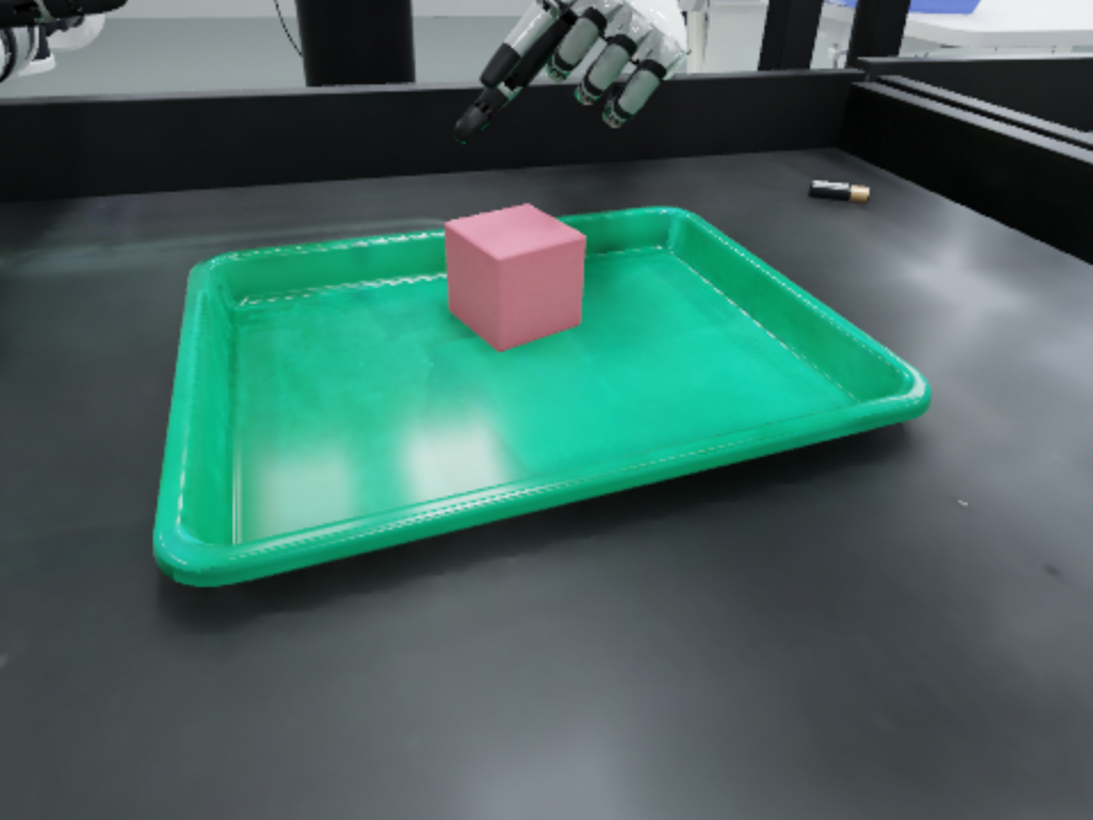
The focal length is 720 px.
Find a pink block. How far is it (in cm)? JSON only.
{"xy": [523, 282], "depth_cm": 38.9}
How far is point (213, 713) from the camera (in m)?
0.223
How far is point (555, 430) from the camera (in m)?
0.345
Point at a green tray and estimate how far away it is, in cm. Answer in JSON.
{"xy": [427, 432], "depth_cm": 34.0}
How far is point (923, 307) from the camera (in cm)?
47.4
